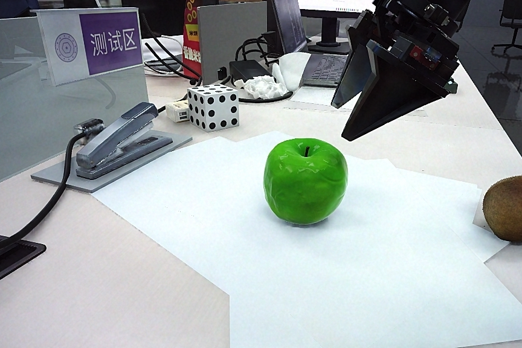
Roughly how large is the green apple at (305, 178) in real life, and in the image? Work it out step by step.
Actual span ≈ 8.2 cm
Opposite edges: (301, 224), (309, 137)
Span in the image = √((309 - 301)² + (224 - 137)²) = 87 px
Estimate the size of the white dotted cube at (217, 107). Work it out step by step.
Actual span ≈ 7.9 cm
Opposite edges: (189, 110), (238, 105)
Span in the image = √((238 - 189)² + (110 - 105)²) = 49 px
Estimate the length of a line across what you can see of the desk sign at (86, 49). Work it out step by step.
Actual span ≈ 8.9 cm
Opposite edges: (82, 7), (90, 78)
Span in the image = √((90 - 82)² + (78 - 7)²) = 71 px
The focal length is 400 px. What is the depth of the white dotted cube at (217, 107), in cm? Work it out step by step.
Distance from the camera = focal length × actual span / span in the image = 400 × 7.9 / 49 = 64.5 cm
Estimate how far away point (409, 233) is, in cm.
36.5
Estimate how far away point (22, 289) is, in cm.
28.6
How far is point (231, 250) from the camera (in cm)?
33.4
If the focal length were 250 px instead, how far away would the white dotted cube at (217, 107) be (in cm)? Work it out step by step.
Distance from the camera = focal length × actual span / span in the image = 250 × 7.9 / 49 = 40.3 cm
